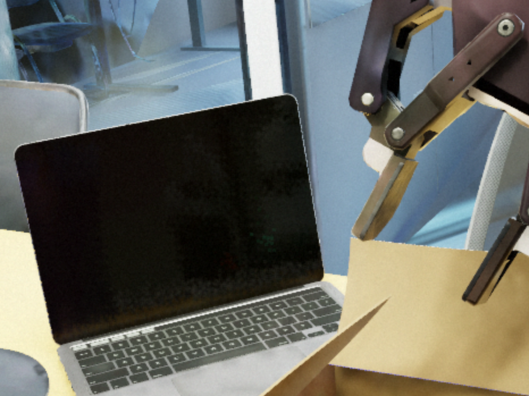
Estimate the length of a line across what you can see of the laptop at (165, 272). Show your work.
Actual size ≈ 30.3 cm
Endpoints: (44, 302), (318, 235)
Size in pixels = √((318 − 44)² + (302 − 235)²) = 282 px
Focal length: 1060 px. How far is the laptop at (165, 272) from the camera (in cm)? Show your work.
Depth = focal length × actual size / size in pixels = 1060 × 30.3 / 282 = 113.9 cm
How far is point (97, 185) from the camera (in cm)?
107.6
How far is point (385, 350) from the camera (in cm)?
53.1
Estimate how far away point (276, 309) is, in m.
1.108
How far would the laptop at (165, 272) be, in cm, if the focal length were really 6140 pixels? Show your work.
Depth = focal length × actual size / size in pixels = 6140 × 30.3 / 282 = 659.7 cm
